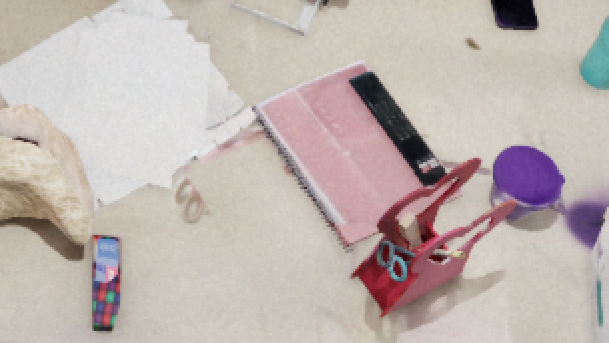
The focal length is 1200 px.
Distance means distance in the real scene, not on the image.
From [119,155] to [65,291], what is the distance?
23.8 cm

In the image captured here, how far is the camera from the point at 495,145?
1993 millimetres

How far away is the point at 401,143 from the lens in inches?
75.70

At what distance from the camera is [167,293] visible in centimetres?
172.0

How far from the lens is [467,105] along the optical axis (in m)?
2.023

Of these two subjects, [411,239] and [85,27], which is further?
[85,27]

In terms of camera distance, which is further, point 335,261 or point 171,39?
point 171,39

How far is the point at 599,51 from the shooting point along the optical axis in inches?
80.44

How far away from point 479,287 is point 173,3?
682 millimetres

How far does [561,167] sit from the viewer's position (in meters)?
2.001

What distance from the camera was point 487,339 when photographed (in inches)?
70.97

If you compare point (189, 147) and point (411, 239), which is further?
point (189, 147)

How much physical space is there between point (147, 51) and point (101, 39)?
7.5 centimetres

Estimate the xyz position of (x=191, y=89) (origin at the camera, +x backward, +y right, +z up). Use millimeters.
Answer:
(-1904, -180, 130)

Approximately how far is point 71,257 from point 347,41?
24.46 inches

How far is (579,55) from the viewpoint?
214.0 centimetres

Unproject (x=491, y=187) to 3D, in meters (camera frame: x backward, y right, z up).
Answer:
(-1.904, 0.295, -0.025)
